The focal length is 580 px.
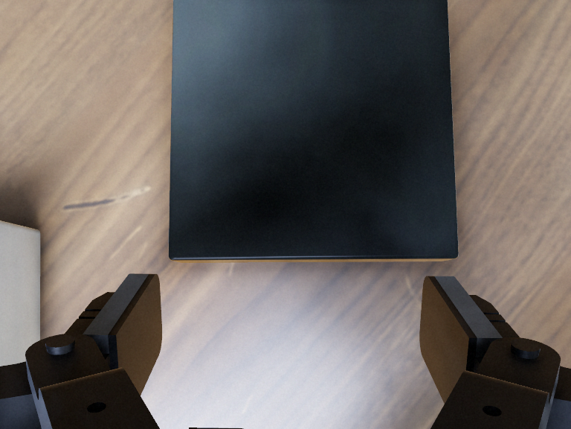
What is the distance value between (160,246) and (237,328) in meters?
0.048

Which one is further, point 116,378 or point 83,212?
point 83,212

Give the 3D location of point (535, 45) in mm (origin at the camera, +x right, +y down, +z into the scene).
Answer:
(113, -76, 262)

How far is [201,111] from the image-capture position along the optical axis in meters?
0.235

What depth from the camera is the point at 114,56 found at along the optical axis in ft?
0.854

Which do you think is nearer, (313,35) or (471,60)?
(313,35)

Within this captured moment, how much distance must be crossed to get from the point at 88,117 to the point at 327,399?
0.524 ft

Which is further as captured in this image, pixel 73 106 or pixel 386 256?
pixel 73 106

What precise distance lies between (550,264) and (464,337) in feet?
0.507

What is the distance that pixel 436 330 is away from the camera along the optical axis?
136mm

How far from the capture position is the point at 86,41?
0.261m

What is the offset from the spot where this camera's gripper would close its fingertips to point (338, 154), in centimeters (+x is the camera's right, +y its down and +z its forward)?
(2.0, -4.9, 8.1)

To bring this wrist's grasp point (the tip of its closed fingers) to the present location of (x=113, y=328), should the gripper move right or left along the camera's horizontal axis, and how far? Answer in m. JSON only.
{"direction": "left", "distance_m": 0.036}

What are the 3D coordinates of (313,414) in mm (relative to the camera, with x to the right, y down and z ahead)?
(12, 83, 241)

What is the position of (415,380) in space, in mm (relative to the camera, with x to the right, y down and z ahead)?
(55, 69, 243)

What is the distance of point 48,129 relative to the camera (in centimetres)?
25.6

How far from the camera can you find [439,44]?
0.239 m

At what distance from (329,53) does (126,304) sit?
0.491 ft

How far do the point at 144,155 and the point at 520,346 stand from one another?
0.189 metres

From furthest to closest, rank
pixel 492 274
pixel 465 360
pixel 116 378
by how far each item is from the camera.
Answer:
pixel 492 274 > pixel 465 360 > pixel 116 378

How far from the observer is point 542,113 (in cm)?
25.8

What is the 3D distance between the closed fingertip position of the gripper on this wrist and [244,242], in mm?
79

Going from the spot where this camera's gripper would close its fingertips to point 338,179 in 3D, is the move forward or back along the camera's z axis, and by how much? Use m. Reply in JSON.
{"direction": "forward", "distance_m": 0.080}

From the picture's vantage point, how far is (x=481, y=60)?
26.1 centimetres

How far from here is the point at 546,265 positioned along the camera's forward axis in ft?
0.817

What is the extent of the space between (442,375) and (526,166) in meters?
0.153

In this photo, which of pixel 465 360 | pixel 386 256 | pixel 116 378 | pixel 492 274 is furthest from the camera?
pixel 492 274
